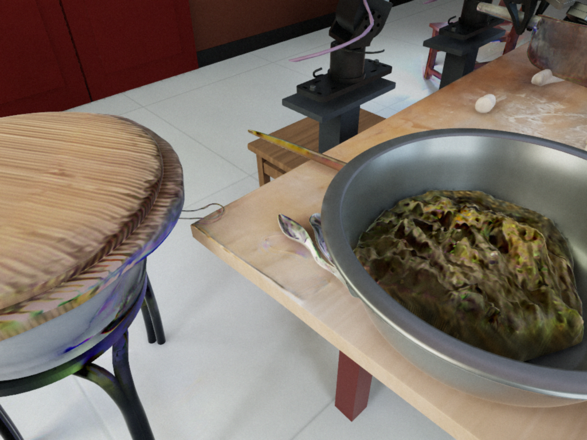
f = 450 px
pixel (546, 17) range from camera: 848 mm
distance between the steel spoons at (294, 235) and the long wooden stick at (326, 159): 164 mm
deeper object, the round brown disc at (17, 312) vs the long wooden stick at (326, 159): the long wooden stick
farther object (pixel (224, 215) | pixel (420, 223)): pixel (224, 215)
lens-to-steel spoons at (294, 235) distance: 549 mm
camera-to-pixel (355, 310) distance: 465 mm
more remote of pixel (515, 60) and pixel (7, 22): pixel (7, 22)
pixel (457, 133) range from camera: 520 mm
